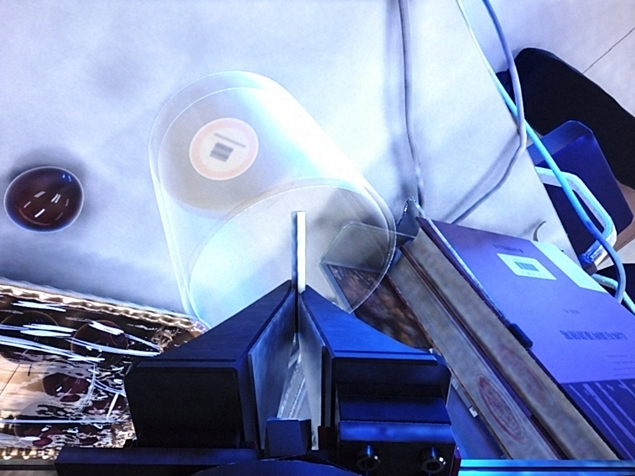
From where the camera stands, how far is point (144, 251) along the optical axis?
25.8 cm

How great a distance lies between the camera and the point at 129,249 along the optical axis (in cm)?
25.3

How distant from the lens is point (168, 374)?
0.12 metres

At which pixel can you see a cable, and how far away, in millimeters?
(495, 17), 306 millimeters

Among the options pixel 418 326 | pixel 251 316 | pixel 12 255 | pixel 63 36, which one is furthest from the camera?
pixel 418 326

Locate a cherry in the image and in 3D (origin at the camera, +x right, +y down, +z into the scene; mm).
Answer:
(38, 195), at (-108, -16, 195)

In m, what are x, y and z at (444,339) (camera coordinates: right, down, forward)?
(0.066, 0.053, 0.262)

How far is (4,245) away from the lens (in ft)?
0.74

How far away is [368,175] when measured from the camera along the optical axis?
11.16 inches

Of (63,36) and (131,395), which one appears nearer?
(131,395)

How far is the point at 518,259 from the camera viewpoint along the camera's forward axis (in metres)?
0.30

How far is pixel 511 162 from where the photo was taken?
12.22 inches

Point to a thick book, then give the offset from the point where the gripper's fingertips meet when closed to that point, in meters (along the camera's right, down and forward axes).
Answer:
(431, 320), offset (0.069, 0.024, 0.076)

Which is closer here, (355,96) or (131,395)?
(131,395)

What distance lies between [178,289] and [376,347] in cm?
18.7

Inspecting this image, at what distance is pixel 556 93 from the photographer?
4.040 feet

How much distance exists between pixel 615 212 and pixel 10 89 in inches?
44.16

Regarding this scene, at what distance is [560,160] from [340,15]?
29.49 inches

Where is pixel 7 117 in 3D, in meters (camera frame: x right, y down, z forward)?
(-0.118, -0.046, 0.191)

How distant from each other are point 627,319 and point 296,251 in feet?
0.77

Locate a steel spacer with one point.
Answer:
[297, 264]
